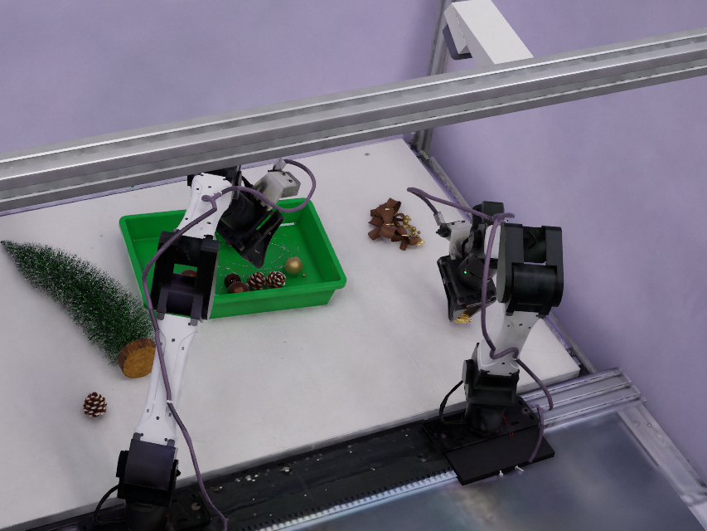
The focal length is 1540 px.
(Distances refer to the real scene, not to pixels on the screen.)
- point-to-point distance the point at (628, 56)–the point at (705, 144): 0.78 metres
- the point at (605, 10) camera distance: 2.60 metres
- nearest to cam (the point at (628, 56)|the point at (129, 394)): The point at (628, 56)
